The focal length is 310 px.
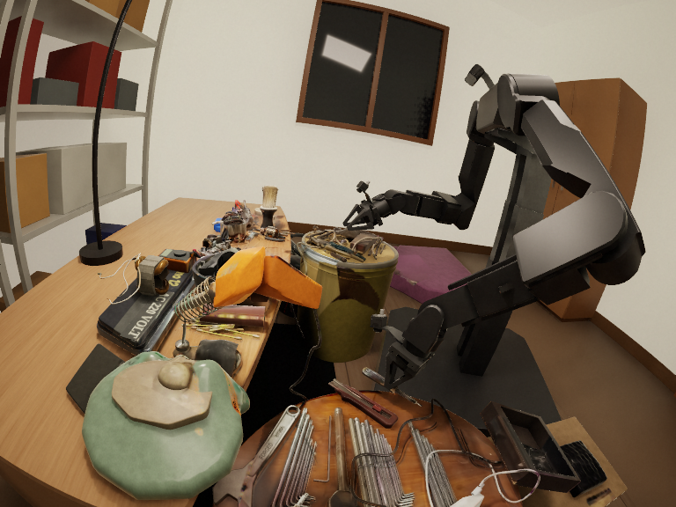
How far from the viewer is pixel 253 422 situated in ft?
2.78

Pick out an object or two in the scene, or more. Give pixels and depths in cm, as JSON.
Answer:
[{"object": "wrench", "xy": [237, 481], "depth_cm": 34.0}, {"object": "green rounded slab", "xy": [145, 420], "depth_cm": 22.1}, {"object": "dark open box", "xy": [517, 425], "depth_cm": 48.2}]

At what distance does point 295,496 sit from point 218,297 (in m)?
0.31

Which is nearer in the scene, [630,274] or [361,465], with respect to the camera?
[630,274]

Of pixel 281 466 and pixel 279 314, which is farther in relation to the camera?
pixel 279 314

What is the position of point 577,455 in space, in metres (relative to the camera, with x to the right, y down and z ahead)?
(0.523, 0.441, 0.414)

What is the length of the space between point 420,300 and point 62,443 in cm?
182.6

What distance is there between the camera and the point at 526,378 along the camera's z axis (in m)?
0.84

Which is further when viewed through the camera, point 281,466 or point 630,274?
point 281,466

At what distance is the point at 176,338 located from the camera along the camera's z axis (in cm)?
41.2

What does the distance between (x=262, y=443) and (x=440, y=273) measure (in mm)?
1837

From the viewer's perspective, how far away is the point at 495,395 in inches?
30.21

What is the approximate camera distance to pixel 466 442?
0.47m

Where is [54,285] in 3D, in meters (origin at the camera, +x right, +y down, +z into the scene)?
(-0.590, 0.067, 0.438)

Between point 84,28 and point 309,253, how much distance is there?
1.48 metres

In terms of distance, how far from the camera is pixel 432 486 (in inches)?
14.61

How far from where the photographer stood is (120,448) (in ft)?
0.63

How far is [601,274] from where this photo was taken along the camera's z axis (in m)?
0.29
